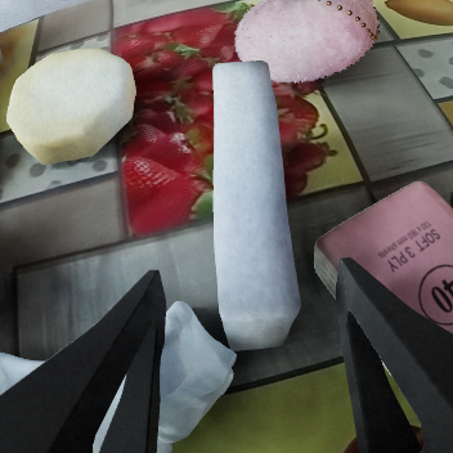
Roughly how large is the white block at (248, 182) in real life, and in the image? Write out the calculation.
Real span ≈ 9.7 cm
Edge pixels: (237, 61), (263, 348)
Apparent span = √((263 - 237)² + (348 - 61)²) = 288 px
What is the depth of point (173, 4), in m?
0.252
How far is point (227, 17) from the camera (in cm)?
24.2
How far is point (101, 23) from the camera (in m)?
0.245
